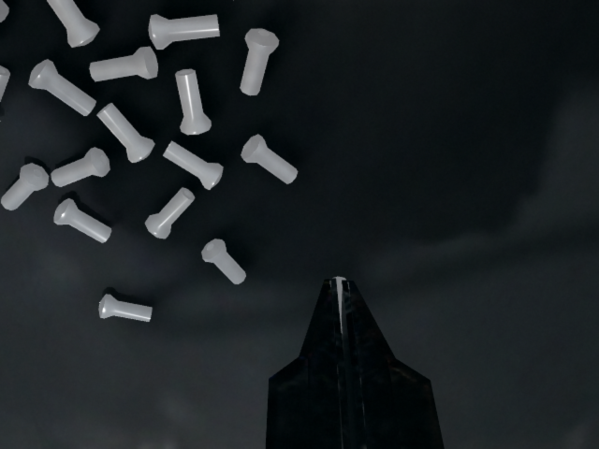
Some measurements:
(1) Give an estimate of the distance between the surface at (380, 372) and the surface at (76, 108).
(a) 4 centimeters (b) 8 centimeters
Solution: b
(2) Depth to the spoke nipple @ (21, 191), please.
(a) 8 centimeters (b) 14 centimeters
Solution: b
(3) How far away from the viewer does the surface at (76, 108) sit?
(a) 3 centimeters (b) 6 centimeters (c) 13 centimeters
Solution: c
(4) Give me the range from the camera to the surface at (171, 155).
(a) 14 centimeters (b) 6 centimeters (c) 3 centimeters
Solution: a
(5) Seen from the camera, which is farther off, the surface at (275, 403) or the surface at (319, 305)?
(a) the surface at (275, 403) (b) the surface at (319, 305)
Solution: b
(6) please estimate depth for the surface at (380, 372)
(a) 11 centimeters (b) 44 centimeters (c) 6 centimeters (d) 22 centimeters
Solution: a
